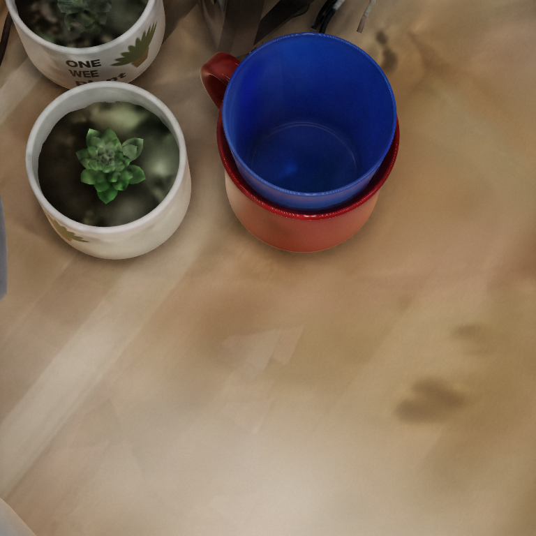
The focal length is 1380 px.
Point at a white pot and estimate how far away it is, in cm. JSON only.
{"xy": [125, 137], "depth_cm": 71.1}
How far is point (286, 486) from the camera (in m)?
0.705
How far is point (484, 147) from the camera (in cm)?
75.1
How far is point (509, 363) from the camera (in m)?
0.722
